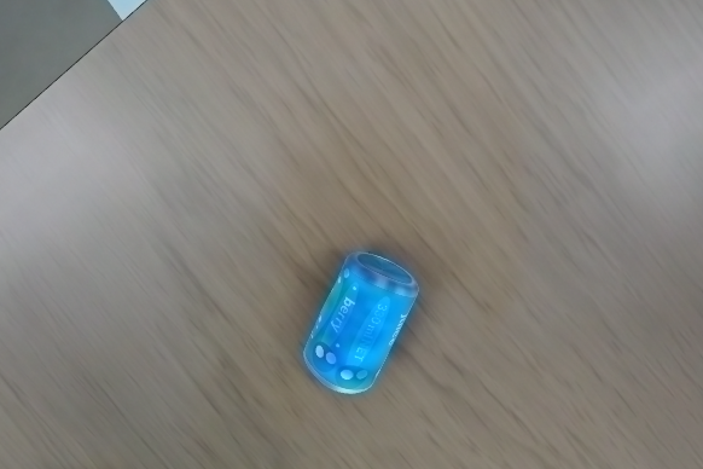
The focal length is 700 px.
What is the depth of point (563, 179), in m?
0.195
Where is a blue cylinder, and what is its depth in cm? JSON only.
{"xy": [371, 305], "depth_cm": 18.3}
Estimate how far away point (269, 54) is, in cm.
19.1
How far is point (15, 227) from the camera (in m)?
0.208
